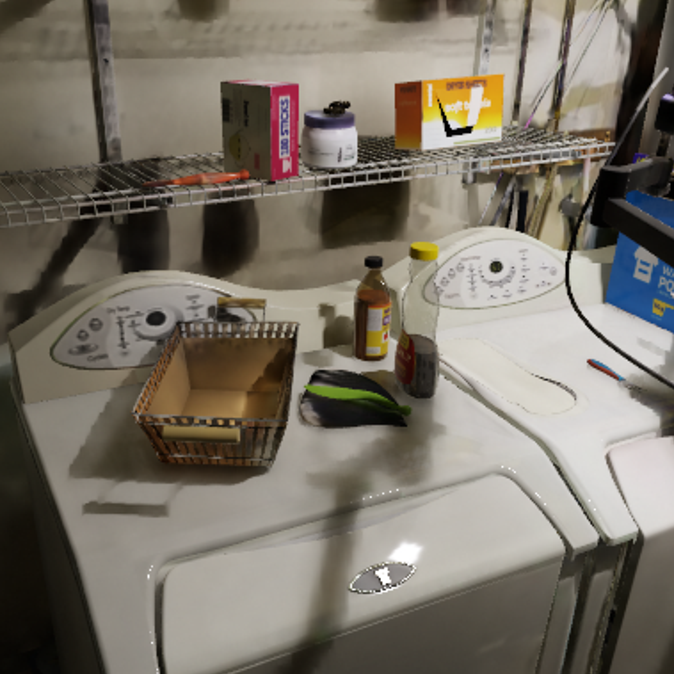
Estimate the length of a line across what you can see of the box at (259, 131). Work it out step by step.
Actual size ≈ 15.2 cm
Edges: (259, 80), (259, 179)
Size in pixels = 179 - 80 = 99 px
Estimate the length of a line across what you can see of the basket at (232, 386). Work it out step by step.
Actual size ≈ 20.4 cm
Edges: (149, 373), (291, 390)
Size in pixels = √((291 - 149)² + (390 - 373)²) = 143 px
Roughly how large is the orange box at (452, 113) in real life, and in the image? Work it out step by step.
Actual size ≈ 20.3 cm
Edges: (394, 118), (503, 109)
Size in pixels = √((503 - 394)² + (118 - 109)²) = 109 px
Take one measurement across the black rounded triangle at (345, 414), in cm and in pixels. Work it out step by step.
Actual size ≈ 16.7 cm
Edges: (300, 406), (407, 425)
Size in pixels = √((407 - 300)² + (425 - 406)²) = 109 px
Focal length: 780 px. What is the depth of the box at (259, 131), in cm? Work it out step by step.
Distance = focal length · actual size / size in pixels = 780 · 15.2 / 99 = 119.8 cm
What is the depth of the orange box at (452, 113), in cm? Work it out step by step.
Distance = focal length · actual size / size in pixels = 780 · 20.3 / 109 = 145.3 cm
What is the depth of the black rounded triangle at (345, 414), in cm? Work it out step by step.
Distance = focal length · actual size / size in pixels = 780 · 16.7 / 109 = 119.5 cm
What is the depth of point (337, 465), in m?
1.101
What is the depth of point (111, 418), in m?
1.203
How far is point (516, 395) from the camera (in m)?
1.274
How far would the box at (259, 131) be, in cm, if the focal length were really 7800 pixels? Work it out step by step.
Distance = focal length · actual size / size in pixels = 7800 · 15.2 / 99 = 1197.6 cm
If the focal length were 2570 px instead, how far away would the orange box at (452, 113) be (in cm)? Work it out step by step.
Distance = focal length · actual size / size in pixels = 2570 · 20.3 / 109 = 478.6 cm
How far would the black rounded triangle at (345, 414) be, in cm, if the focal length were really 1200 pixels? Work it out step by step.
Distance = focal length · actual size / size in pixels = 1200 · 16.7 / 109 = 183.9 cm
